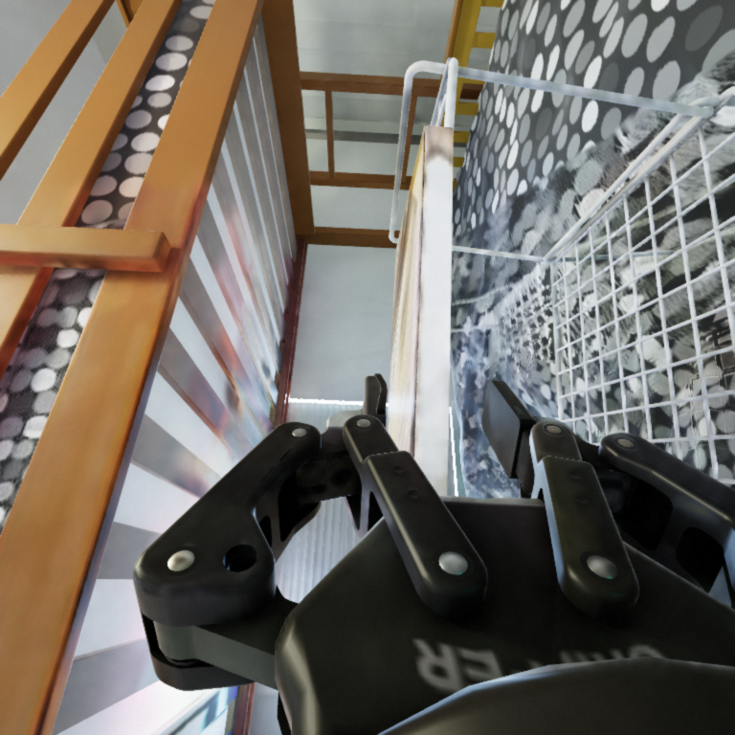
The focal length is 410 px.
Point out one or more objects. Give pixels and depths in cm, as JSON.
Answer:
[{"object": "brown rectangular slab", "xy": [426, 241], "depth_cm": 17.8}, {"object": "white wire shelf rack", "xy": [700, 107], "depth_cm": 27.4}]

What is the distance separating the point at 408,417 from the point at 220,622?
117 mm

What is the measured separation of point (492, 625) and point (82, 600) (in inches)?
18.74

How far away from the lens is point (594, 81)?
0.66 m

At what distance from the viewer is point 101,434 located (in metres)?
0.46

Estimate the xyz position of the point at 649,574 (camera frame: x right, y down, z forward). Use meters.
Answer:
(0.053, 0.039, 0.078)

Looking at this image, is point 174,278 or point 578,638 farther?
point 174,278

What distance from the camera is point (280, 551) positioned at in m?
0.11

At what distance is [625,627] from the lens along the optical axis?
6.7 cm

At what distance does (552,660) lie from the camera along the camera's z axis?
6.2 cm

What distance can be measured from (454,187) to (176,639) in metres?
1.80

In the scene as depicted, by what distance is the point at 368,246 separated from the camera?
196.3 cm

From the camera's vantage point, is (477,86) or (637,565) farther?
(477,86)

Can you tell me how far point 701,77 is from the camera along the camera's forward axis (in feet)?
1.52

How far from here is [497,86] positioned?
1.18 metres

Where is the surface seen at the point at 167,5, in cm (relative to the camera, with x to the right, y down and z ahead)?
(-43.5, -79.0, 90.1)

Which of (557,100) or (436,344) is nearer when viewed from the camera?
(436,344)

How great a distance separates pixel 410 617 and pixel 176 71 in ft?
3.49
